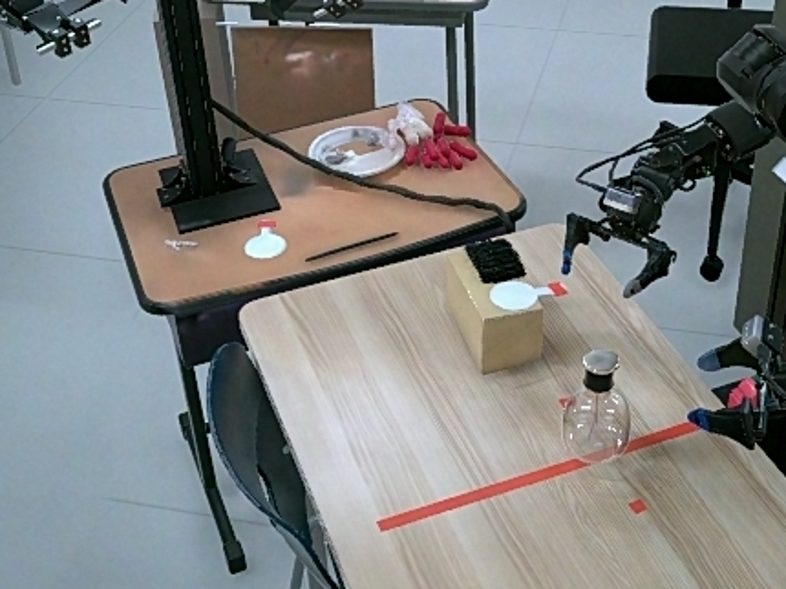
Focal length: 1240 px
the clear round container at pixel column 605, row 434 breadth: 0.09 m
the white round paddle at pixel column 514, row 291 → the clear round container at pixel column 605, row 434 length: 0.29 m
